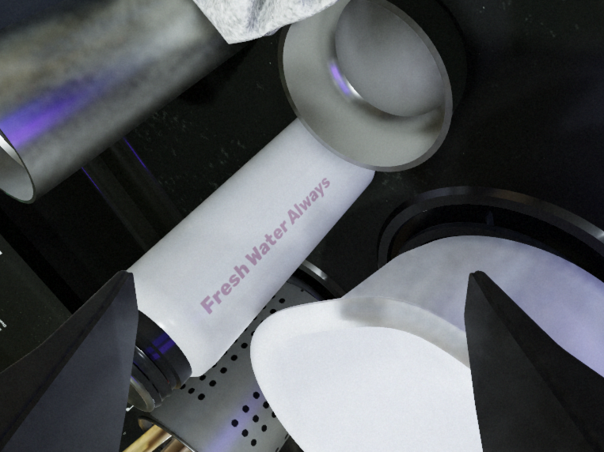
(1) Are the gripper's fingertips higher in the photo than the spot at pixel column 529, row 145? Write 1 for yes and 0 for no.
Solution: 0
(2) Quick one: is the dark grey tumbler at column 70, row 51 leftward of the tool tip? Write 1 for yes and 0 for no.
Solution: 1
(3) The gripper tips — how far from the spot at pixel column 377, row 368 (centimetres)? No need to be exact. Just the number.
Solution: 35
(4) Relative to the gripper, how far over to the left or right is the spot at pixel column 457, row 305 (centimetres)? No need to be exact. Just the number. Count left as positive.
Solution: -8
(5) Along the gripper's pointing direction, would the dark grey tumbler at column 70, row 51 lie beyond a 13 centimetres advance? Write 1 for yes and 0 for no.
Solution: 1
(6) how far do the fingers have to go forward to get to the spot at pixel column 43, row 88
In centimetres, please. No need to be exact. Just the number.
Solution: 15
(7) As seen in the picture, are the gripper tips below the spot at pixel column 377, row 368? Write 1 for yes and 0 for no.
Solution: 0
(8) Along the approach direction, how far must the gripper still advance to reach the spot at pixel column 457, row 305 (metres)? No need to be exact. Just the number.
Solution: 0.13
